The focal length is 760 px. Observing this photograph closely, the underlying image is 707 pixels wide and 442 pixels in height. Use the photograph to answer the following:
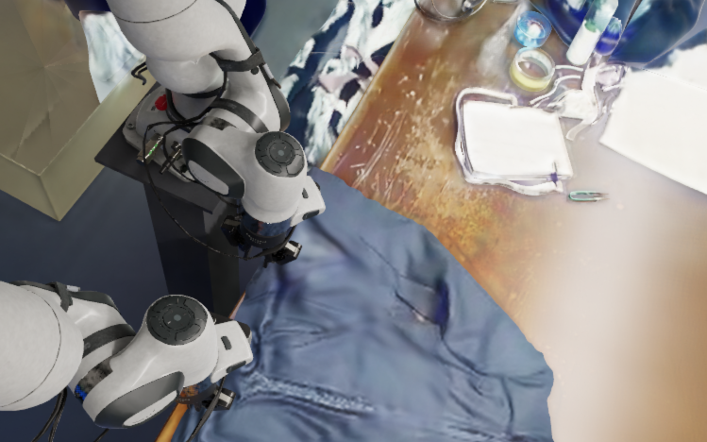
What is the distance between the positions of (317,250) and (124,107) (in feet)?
3.81

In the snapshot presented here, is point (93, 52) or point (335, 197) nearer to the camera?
point (335, 197)

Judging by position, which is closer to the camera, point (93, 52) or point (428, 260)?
point (428, 260)

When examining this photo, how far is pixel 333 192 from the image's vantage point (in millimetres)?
1484

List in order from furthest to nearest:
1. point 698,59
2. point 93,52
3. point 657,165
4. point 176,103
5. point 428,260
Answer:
1. point 93,52
2. point 698,59
3. point 657,165
4. point 428,260
5. point 176,103

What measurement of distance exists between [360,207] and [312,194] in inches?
10.34

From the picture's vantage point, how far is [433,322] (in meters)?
1.37

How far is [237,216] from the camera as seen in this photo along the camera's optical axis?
118.8cm

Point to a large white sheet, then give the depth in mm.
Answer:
(666,113), 1700 mm

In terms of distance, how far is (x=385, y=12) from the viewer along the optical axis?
6.506 feet

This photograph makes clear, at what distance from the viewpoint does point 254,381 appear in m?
1.28

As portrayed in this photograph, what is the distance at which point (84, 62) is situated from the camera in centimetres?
256.0

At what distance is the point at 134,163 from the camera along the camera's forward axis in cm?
146.1

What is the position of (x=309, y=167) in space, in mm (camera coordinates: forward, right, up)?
(1856, -103, 127)

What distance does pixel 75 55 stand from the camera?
2.57m

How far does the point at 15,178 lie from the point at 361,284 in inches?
48.17

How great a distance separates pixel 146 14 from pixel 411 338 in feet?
2.34

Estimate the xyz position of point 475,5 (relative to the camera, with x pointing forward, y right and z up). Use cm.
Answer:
(176.1, 28.5, 50.2)
